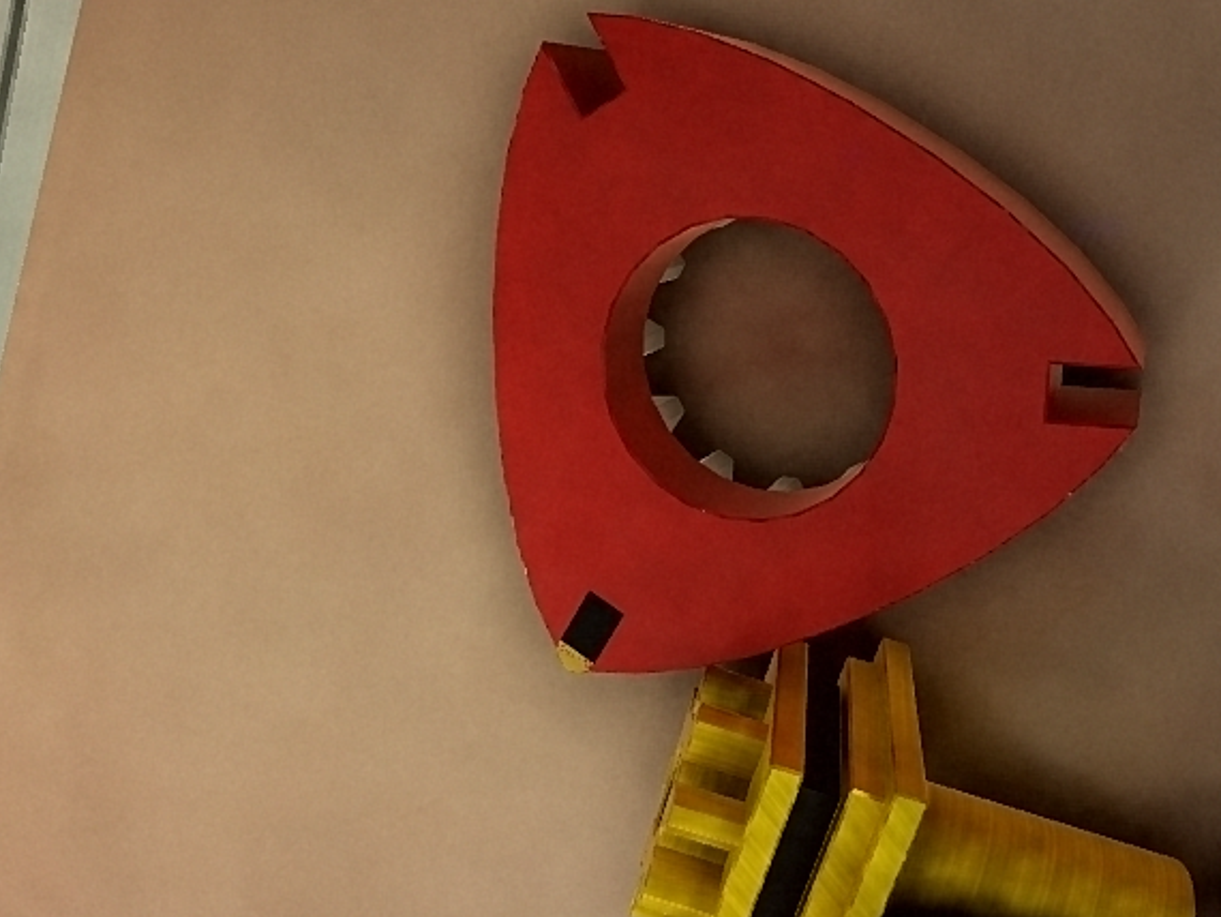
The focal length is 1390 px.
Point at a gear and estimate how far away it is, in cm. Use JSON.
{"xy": [772, 821], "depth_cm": 16.1}
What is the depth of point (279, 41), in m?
0.202
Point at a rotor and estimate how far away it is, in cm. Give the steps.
Position in the image: (853, 166)
Opposite edges: (494, 343), (1145, 343)
Apparent size = 1145 - 494 = 651 px
Physical size: about 7.9 cm
Distance = focal length * physical size / apparent size = 1390 * 7.9 / 651 = 16.9 cm
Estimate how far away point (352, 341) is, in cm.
21.0
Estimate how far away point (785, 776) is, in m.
0.159
